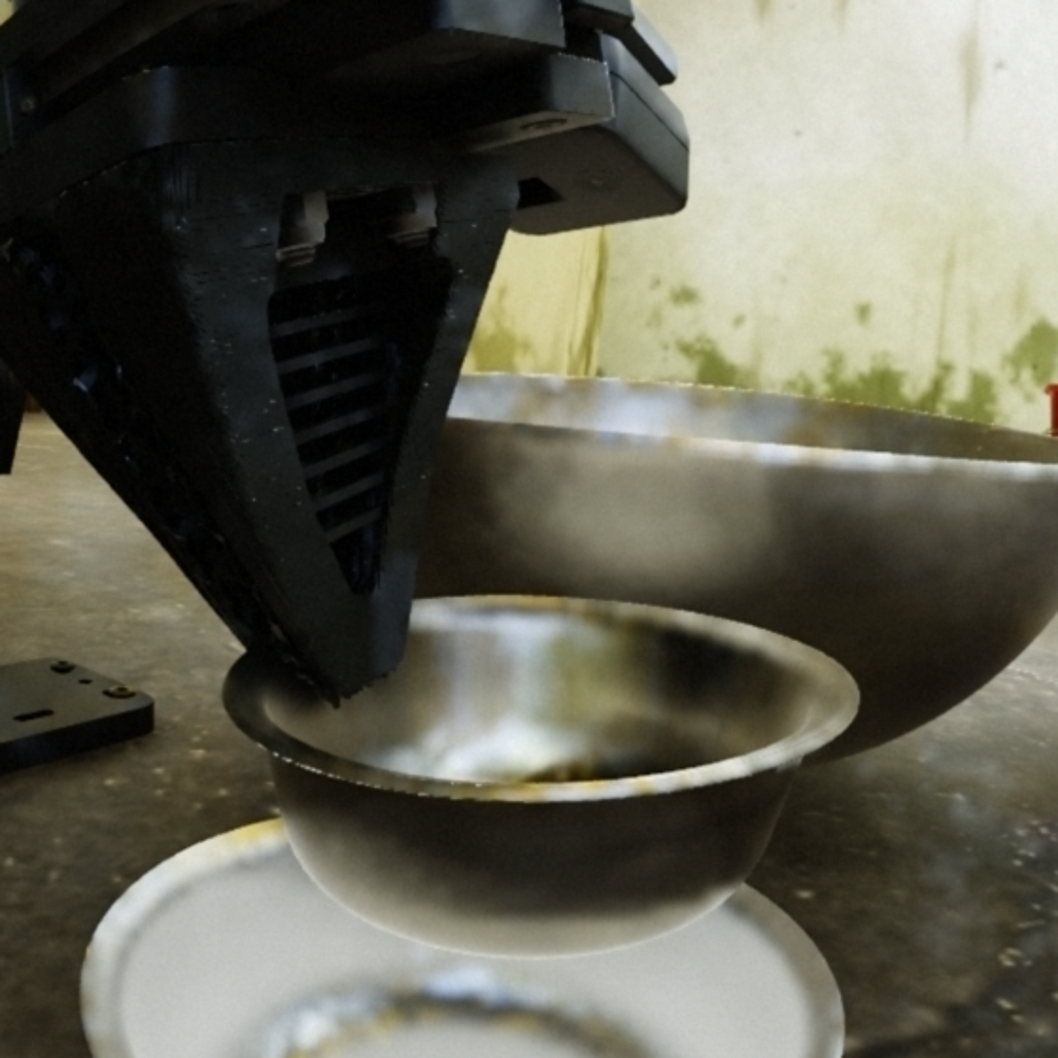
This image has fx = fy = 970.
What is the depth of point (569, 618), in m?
0.158
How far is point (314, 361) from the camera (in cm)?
12.0
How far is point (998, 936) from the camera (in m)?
0.219
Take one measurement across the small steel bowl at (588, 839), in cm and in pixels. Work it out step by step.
Physical span: about 5.7 cm
Opposite edges: (270, 767), (789, 787)
Span in pixels = sqrt((789 - 270)^2 + (787 - 767)^2) = 519 px
